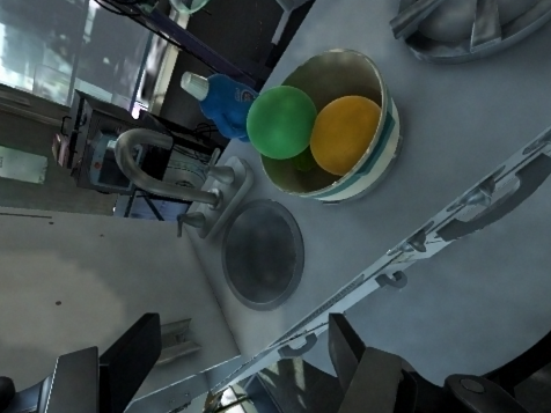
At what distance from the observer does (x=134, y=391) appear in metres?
0.084

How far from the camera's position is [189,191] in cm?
36.8

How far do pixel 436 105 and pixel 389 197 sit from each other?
90 millimetres

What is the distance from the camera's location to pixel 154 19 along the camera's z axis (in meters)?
1.511

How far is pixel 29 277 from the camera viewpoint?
26.7cm

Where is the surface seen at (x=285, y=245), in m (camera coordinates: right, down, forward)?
(0.015, 0.069, 0.410)

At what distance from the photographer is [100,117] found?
1354 millimetres

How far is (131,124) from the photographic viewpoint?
4.807ft

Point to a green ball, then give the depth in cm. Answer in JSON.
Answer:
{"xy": [278, 109], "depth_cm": 20.9}

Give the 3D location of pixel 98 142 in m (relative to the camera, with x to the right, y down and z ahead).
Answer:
(-0.935, -0.324, 1.319)

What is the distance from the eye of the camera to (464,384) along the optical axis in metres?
0.063

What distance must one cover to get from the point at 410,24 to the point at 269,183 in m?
0.219

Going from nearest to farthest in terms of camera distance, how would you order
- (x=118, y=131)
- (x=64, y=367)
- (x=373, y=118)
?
(x=64, y=367), (x=373, y=118), (x=118, y=131)

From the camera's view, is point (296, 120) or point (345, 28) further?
point (345, 28)

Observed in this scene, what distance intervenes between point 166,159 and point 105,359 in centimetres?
170.1

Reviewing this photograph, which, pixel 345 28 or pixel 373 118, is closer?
pixel 373 118

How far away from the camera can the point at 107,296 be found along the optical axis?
30.3 centimetres

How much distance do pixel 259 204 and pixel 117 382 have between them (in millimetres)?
304
